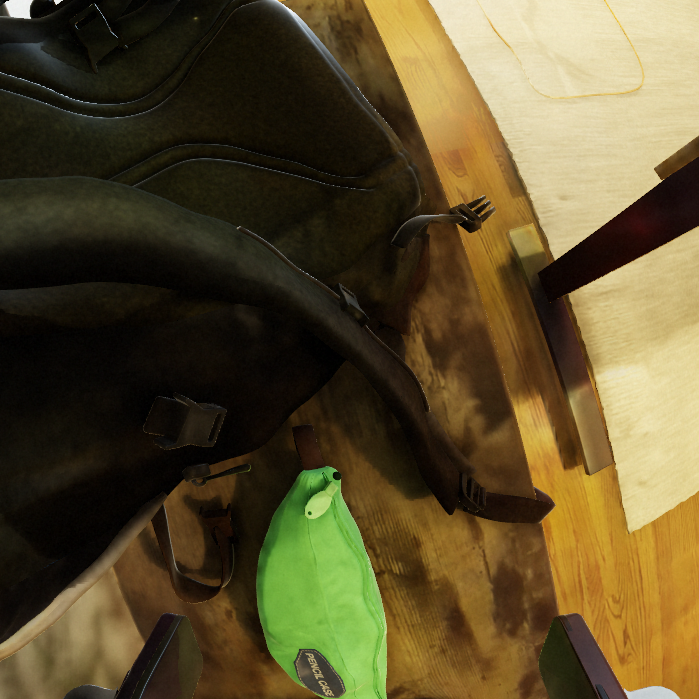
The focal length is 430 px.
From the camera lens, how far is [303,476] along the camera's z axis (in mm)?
255

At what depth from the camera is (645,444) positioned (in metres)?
1.011

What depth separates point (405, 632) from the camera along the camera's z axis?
11.18 inches

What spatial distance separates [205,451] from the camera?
20.3 centimetres

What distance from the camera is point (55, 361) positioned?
141 millimetres

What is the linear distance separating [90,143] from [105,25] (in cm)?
8.7

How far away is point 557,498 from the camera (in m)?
1.020

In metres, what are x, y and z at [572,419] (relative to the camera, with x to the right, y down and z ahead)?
(0.558, 0.184, 0.966)

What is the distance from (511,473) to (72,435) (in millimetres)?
281

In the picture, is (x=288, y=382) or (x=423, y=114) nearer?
(x=288, y=382)

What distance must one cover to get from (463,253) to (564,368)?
802mm

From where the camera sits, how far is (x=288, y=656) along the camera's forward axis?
248mm

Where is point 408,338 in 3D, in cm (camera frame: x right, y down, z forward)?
(4.3, -0.8, 30.7)

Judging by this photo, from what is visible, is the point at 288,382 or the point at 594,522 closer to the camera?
the point at 288,382

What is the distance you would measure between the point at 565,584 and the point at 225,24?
1.384m

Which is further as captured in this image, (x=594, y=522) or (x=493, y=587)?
(x=594, y=522)

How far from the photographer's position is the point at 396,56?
3.792 ft
